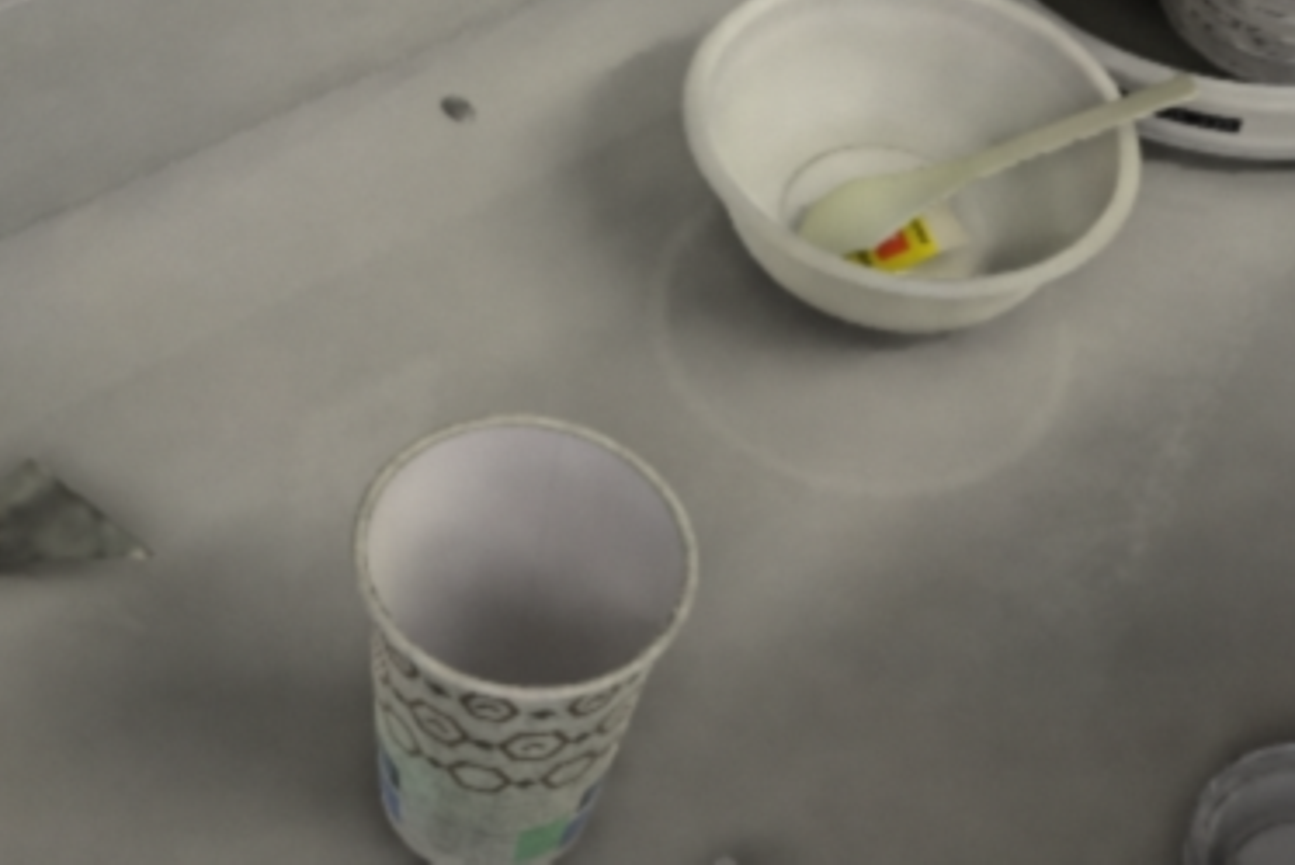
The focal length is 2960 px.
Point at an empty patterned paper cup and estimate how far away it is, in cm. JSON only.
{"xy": [498, 661], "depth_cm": 86.0}
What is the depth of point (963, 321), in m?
0.973
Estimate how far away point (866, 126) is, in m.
1.053
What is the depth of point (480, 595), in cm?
84.1
